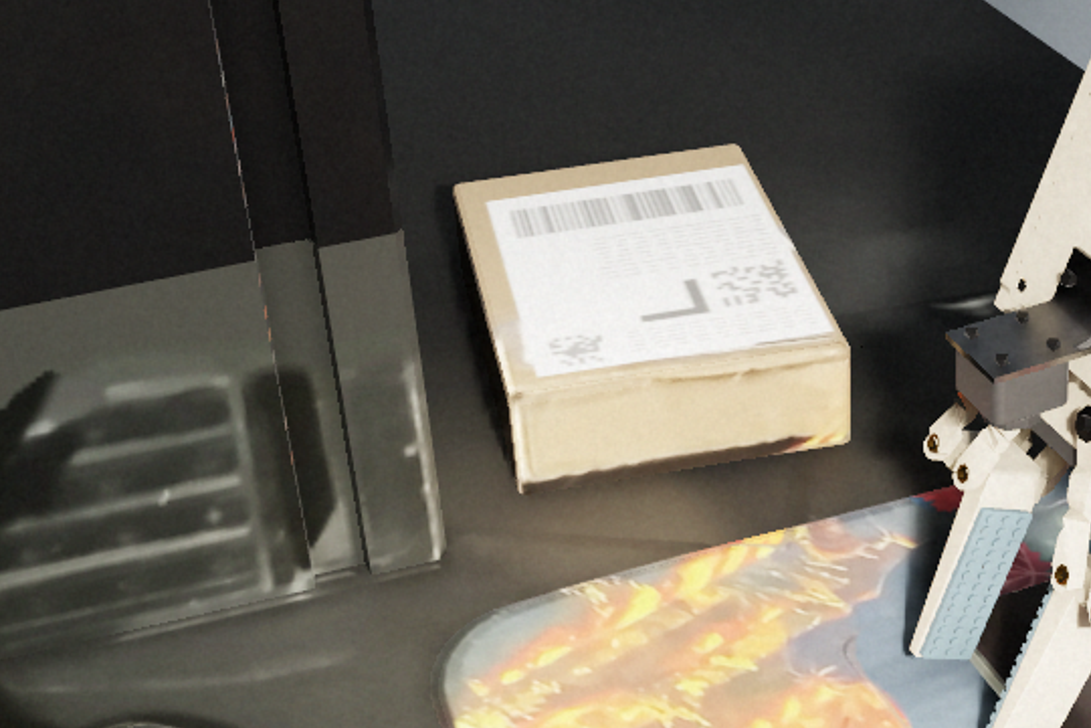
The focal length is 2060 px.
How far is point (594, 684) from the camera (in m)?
0.662
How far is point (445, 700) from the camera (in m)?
0.660
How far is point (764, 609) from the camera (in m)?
0.688
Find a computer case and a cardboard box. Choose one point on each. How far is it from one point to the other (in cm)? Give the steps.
Computer case: at (190, 280), depth ~ 64.3 cm
Cardboard box: at (704, 314), depth ~ 77.3 cm
Difference in the image plane ~ 16.7 cm
Depth difference = 77.3 - 64.3 = 13.0 cm
Straight-line distance = sqrt(difference in the image plane**2 + depth difference**2) = sqrt(16.7**2 + 13.0**2) = 21.2 cm
